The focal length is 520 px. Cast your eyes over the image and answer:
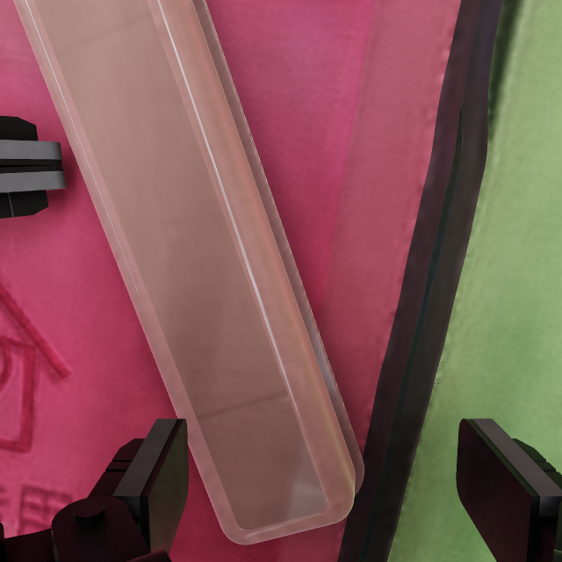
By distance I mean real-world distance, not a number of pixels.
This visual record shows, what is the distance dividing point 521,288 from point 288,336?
77 mm

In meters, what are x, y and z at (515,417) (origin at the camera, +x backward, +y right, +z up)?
(-0.170, 0.077, -0.045)

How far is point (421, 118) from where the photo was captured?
0.155 metres

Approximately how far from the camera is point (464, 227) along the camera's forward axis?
0.523 feet

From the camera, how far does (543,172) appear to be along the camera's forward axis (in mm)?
156

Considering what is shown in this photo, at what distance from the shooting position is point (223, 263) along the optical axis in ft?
0.460

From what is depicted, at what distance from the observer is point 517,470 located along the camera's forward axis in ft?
0.338

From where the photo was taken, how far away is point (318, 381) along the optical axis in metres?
0.154

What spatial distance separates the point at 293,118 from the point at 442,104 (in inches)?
1.74

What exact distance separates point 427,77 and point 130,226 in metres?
0.096

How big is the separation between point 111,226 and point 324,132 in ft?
0.226

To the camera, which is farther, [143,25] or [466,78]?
[466,78]

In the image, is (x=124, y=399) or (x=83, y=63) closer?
(x=83, y=63)

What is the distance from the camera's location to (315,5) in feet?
0.499

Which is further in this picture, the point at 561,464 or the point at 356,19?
the point at 561,464

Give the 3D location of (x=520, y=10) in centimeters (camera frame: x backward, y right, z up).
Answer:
(-14.9, 6.9, 7.8)

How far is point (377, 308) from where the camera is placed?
16.6 cm
